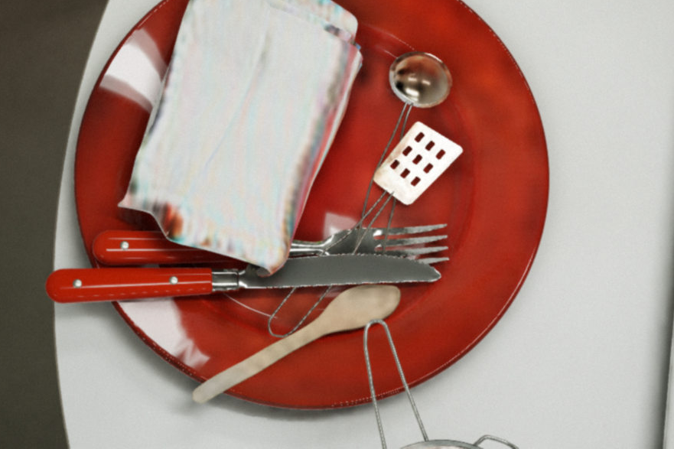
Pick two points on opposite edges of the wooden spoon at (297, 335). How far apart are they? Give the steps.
Real size ≈ 10.7 cm
Endpoints: (222, 371), (398, 288)
Apparent size = √((398 - 222)² + (371 - 288)²) = 195 px
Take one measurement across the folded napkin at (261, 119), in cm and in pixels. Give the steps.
Real size ≈ 9.7 cm
Endpoints: (162, 80), (330, 146)
Apparent size = √((330 - 162)² + (146 - 80)²) = 180 px
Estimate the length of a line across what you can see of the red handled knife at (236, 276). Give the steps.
Real size ≈ 20.7 cm
Endpoints: (45, 287), (432, 266)
Apparent size = √((432 - 45)² + (287 - 266)²) = 388 px
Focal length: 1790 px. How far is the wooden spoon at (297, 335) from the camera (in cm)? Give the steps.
Distance = focal length × real size / apparent size = 1790 × 10.7 / 195 = 98.2 cm
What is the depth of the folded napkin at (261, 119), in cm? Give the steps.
Distance = focal length × real size / apparent size = 1790 × 9.7 / 180 = 96.5 cm
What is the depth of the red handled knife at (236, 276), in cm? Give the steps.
Distance = focal length × real size / apparent size = 1790 × 20.7 / 388 = 95.5 cm
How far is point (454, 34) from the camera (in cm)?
99.9
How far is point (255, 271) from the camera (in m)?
0.958
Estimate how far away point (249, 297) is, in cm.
97.3
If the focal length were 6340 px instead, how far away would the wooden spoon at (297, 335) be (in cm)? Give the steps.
Distance = focal length × real size / apparent size = 6340 × 10.7 / 195 = 347.9 cm
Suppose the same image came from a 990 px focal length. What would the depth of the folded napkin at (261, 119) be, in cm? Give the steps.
Distance = focal length × real size / apparent size = 990 × 9.7 / 180 = 53.4 cm
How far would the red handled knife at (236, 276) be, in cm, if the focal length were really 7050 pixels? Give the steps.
Distance = focal length × real size / apparent size = 7050 × 20.7 / 388 = 376.1 cm
